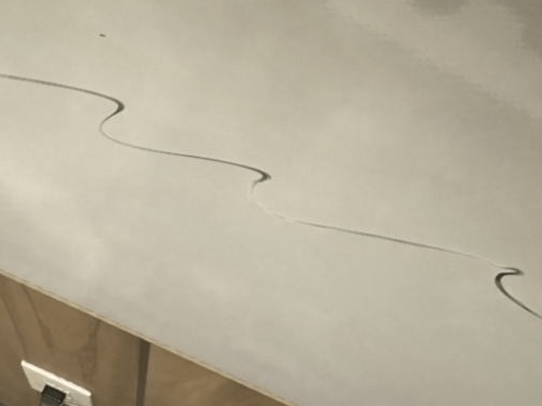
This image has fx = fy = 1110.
Seen from the camera, pixel (67,83) lies at a depth of 459 mm.
Pixel (156,384) has a depth from the camera of 1007 mm.
Seen from the camera, pixel (269,113) lies at a depth of 407 mm.
The photo places pixel (104,377) at a depth of 1094 mm.
From the lens, pixel (334,129) is about 397 mm away.
